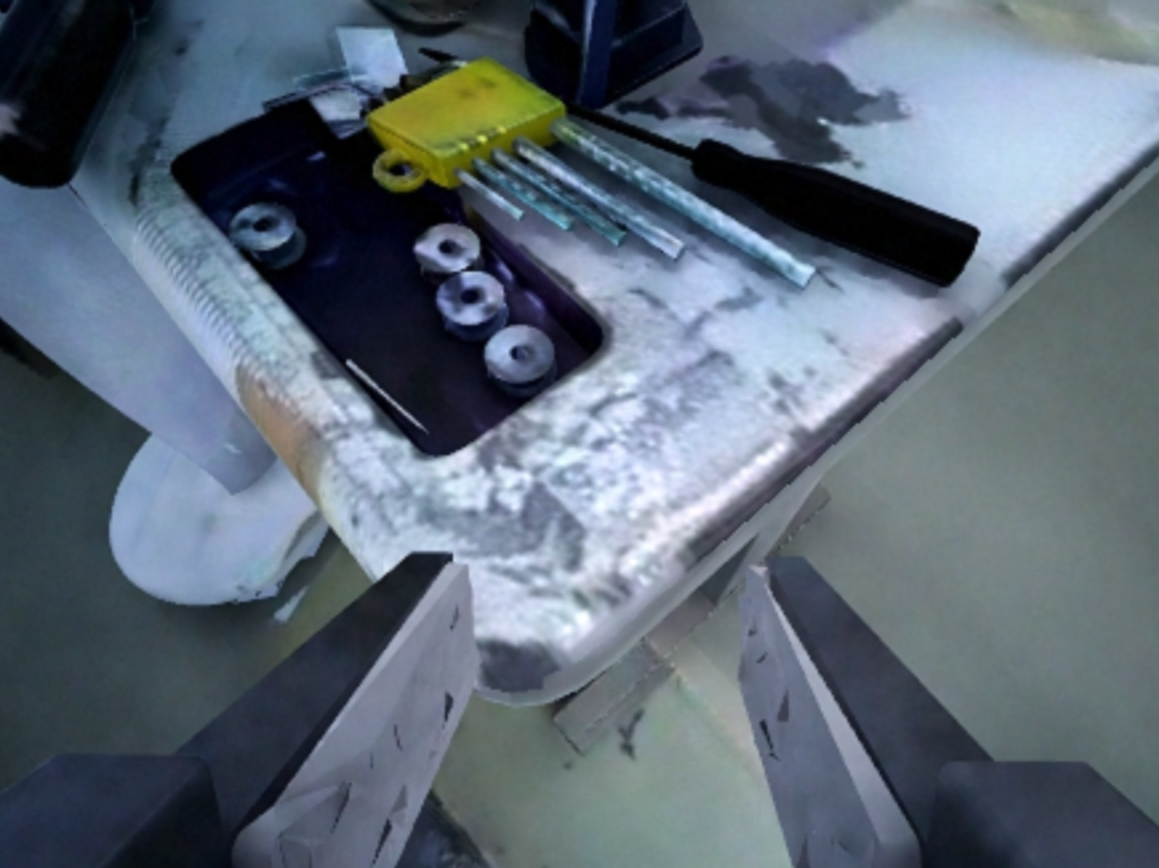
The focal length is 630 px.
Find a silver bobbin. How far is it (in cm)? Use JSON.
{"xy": [270, 227], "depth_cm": 21.1}
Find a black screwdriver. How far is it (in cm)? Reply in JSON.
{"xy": [901, 227], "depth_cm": 19.4}
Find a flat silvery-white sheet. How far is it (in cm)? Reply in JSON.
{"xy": [369, 46], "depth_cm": 24.0}
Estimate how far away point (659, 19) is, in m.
0.233
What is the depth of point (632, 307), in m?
0.198
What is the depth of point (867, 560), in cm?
102.0
